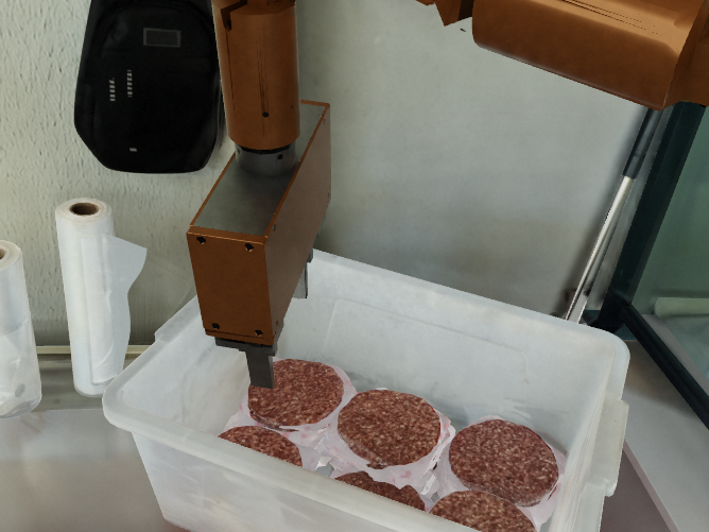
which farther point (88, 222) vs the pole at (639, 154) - the pole at (639, 154)
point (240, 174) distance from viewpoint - 17.4 in
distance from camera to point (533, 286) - 51.2 in
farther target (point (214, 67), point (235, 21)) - point (214, 67)
